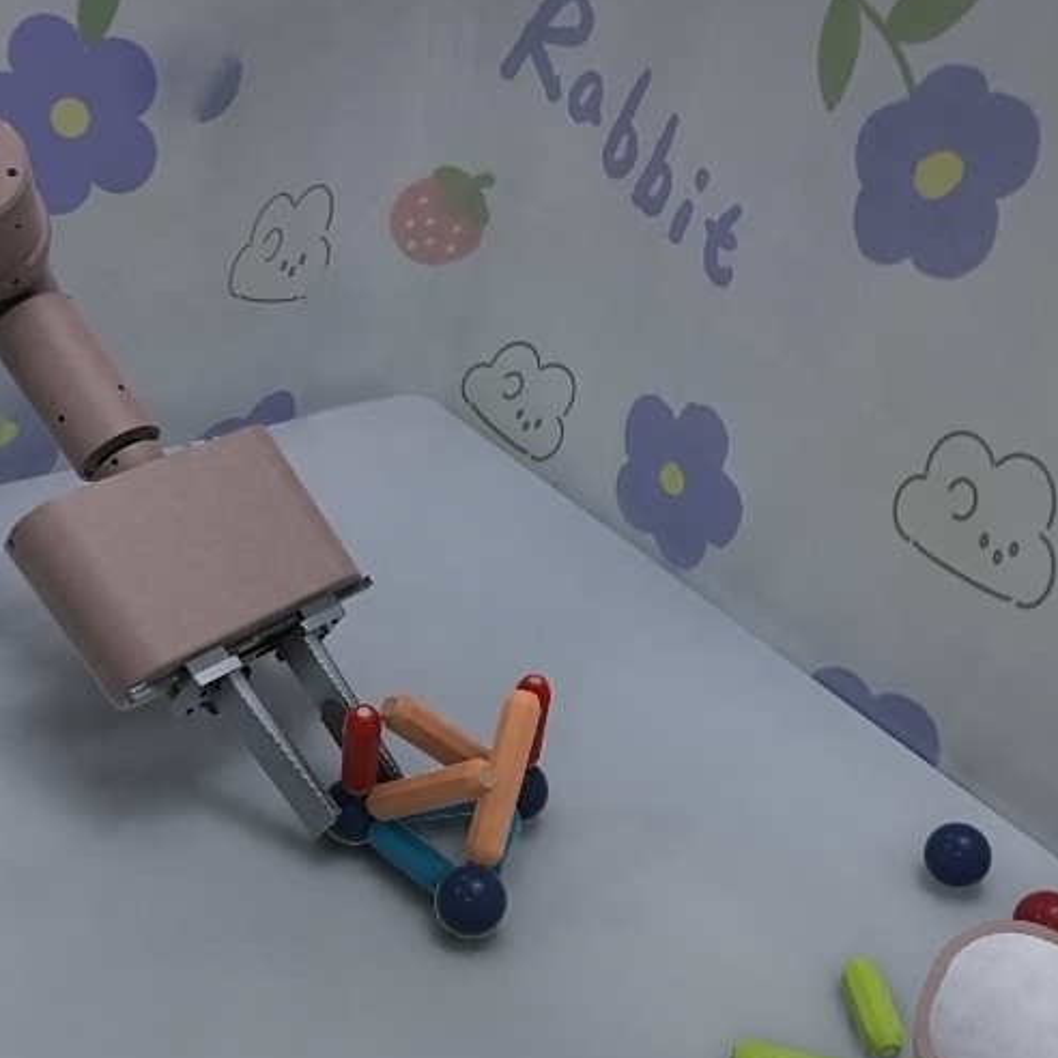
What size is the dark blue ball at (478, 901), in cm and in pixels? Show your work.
Physical size ≈ 3.3 cm
Endpoints: (434, 901), (507, 901)
Size in pixels = 507 - 434 = 73 px
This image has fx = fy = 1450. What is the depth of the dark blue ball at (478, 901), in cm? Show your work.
Depth = focal length · physical size / size in pixels = 1450 · 3.3 / 73 = 65.5 cm
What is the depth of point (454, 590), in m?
0.914
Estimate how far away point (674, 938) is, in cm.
69.3
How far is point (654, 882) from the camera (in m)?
0.722
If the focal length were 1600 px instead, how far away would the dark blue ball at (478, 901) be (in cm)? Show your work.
Depth = focal length · physical size / size in pixels = 1600 · 3.3 / 73 = 72.3 cm
